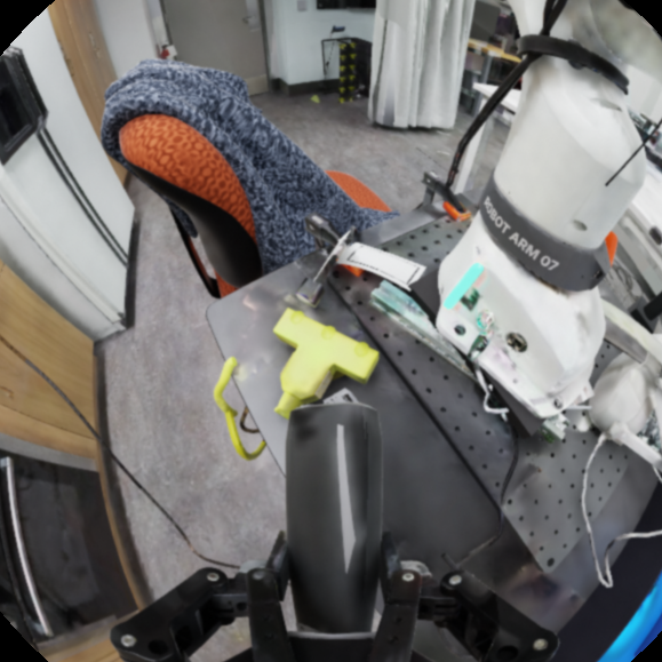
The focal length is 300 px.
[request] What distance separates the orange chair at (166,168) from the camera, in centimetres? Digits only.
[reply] 28.7
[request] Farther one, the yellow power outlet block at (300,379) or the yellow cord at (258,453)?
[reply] yellow cord
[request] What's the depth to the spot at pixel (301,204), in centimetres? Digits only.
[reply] 53.6
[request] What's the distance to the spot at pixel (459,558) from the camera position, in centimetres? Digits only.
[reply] 22.4
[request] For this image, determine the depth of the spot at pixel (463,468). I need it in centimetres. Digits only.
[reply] 27.0
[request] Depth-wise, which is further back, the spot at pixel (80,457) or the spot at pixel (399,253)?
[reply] spot at pixel (80,457)
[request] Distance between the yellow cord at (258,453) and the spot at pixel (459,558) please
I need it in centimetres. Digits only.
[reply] 31.6
